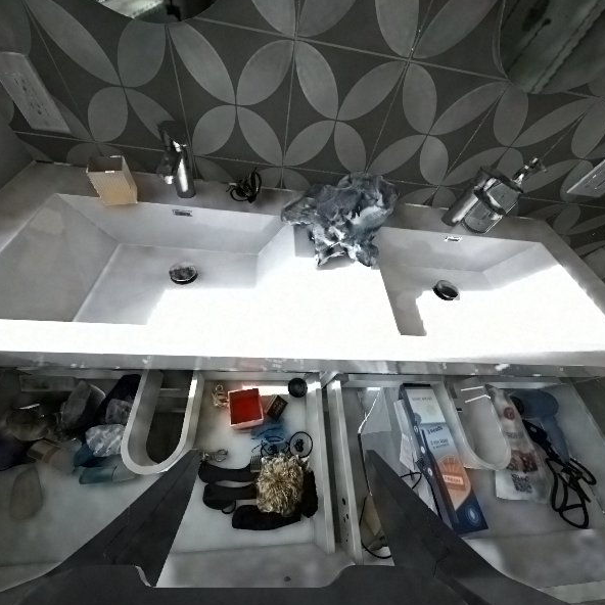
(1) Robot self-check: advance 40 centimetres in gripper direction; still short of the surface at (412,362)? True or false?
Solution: false
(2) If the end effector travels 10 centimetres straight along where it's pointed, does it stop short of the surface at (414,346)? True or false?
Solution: true
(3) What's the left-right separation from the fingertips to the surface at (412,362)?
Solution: right by 22.8 centimetres
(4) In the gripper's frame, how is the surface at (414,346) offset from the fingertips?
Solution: right by 23.7 centimetres; down by 7.2 centimetres; forward by 30.8 centimetres
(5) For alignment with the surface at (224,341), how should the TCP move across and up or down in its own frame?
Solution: left by 10.9 centimetres; down by 4.6 centimetres
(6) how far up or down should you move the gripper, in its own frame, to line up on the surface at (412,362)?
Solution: down by 9.5 centimetres
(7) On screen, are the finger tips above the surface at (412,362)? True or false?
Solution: false
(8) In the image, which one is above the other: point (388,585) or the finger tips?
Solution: the finger tips
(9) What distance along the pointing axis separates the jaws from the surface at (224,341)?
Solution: 26.9 centimetres
